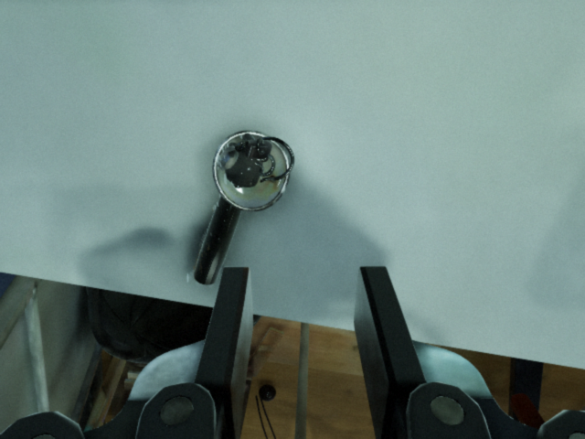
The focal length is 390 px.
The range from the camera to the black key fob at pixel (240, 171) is 150 mm.
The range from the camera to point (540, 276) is 191 mm.
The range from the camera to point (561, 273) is 190 mm.
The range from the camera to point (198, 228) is 177 mm.
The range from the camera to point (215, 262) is 173 mm.
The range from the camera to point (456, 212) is 173 mm.
